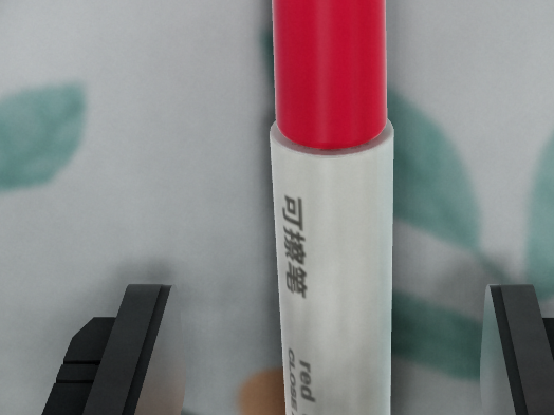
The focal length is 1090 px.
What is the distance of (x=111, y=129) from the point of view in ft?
0.547

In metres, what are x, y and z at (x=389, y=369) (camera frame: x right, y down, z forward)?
(0.018, 0.026, 0.172)

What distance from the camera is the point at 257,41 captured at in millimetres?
158

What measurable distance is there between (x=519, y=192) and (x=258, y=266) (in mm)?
44

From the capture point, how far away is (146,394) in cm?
14.7

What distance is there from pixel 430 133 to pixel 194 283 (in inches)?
1.84

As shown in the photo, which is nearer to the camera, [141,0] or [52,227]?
[141,0]

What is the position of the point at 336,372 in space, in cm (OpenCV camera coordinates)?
(0.9, 2.5, 16.5)

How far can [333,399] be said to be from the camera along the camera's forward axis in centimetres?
16.8

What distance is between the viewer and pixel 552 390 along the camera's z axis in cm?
13.9

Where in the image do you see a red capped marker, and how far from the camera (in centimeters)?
[326,261], 15.5 centimeters

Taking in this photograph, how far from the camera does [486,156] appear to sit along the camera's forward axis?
6.51 inches

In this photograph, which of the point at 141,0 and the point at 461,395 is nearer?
the point at 141,0

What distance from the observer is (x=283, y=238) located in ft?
0.518

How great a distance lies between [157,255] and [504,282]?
0.187 feet

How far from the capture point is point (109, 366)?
0.486ft
